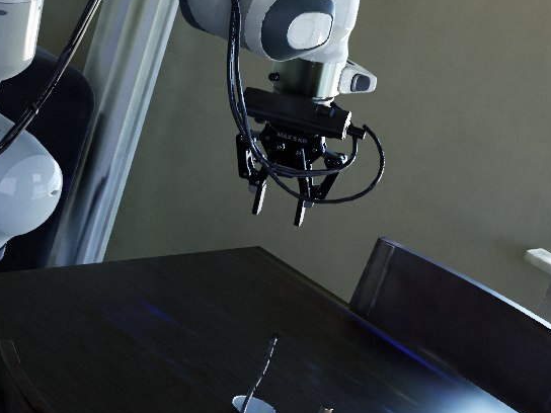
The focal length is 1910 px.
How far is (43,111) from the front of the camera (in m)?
3.874

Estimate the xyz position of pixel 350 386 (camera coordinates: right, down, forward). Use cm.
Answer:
(11.7, 27.9, 297.8)

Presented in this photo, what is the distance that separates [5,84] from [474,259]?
0.983 m

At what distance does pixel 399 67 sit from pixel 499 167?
30.5 centimetres

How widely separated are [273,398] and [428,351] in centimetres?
49.5

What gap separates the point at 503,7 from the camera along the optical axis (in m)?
3.660

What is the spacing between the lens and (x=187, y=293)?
3119 mm

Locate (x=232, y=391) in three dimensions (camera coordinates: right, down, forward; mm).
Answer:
(-64, 273, 2825)

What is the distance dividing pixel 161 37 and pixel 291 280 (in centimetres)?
103.8

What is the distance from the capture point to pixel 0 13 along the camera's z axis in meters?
1.906

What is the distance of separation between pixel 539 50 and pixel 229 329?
0.947 meters

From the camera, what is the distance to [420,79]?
3793mm

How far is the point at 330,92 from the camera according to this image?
7.660ft

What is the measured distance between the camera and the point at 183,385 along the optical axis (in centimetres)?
279.1

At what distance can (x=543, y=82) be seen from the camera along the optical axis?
142.24 inches

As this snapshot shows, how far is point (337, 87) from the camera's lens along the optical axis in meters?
2.342

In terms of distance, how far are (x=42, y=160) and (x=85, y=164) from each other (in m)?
2.375

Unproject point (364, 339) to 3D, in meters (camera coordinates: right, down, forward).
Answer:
(0.146, 0.220, 3.171)
